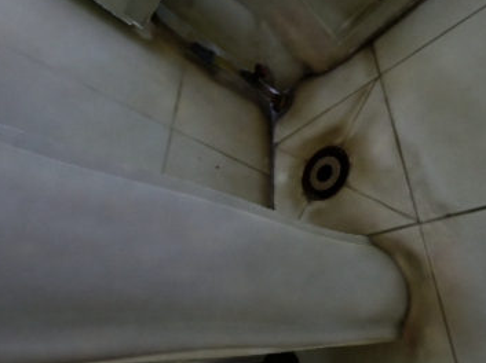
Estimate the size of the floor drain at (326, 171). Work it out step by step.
Actual span ≈ 12.1 cm
Edge pixels: (305, 193), (346, 152)
Span in the image = √((346 - 305)² + (193 - 152)²) = 58 px
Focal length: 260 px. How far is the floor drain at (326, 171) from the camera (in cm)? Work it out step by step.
Distance = focal length × actual span / span in the image = 260 × 12.1 / 58 = 54.2 cm
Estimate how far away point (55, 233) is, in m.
0.12
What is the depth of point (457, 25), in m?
0.41
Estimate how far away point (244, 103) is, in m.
0.65
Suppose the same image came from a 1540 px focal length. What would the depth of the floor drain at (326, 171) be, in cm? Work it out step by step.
Distance = focal length × actual span / span in the image = 1540 × 12.1 / 58 = 321.3 cm
